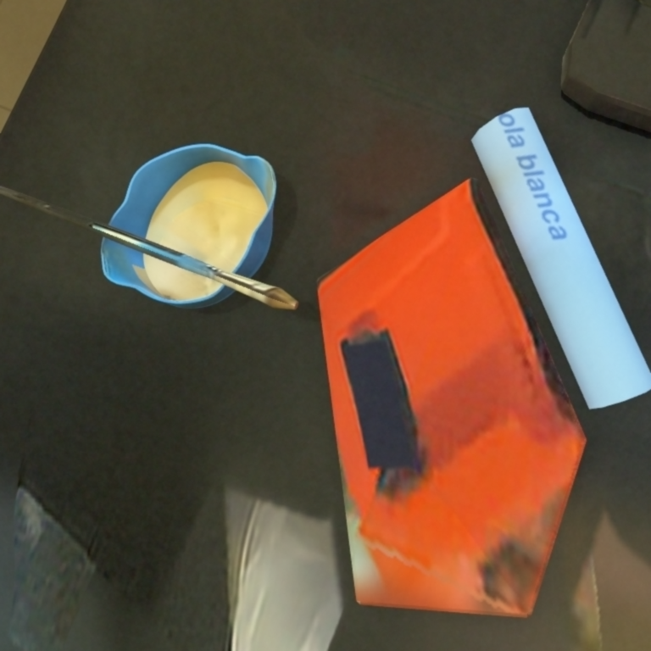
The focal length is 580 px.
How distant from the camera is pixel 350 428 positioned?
0.970 feet

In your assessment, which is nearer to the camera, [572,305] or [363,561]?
[572,305]

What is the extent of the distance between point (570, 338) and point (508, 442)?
0.189 feet

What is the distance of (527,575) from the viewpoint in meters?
0.273

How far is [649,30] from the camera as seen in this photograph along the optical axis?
0.282 meters

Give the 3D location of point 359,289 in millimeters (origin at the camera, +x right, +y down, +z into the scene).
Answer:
(18, -19, 305)

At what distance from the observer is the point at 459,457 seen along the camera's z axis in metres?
0.284

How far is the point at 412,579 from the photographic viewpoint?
28.2 centimetres

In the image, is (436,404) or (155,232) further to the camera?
(155,232)

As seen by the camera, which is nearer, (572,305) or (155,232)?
(572,305)

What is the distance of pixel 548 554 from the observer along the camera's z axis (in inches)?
10.74

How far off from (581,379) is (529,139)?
115 mm

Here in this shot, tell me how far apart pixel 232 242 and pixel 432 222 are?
10.7 centimetres

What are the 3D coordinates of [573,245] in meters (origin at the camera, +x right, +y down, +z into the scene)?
(0.113, -0.037, 0.267)

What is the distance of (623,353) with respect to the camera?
258 millimetres

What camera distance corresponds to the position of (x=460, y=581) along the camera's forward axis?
278 mm

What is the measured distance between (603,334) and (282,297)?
0.145m
